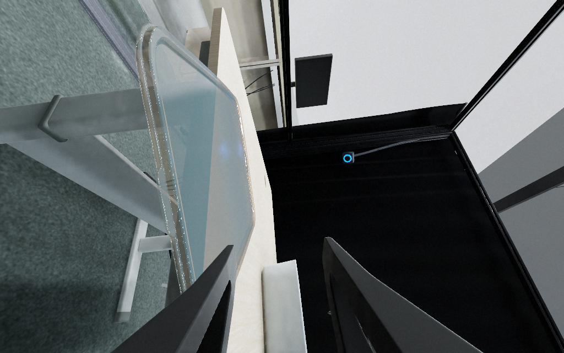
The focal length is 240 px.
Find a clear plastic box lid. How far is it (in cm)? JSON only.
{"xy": [200, 212], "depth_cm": 19.6}
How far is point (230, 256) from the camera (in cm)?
9.8
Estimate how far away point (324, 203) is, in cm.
177.4
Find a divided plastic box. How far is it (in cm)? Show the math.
Position in the image: (280, 281)
Endpoints: (262, 310), (301, 306)
Size in pixels = √((301 - 262)² + (310 - 306)²) = 39 px
Real size ≈ 8.1 cm
Distance from the camera = focal length · real size / size in pixels = 240 · 8.1 / 39 = 49.8 cm
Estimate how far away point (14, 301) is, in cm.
56.4
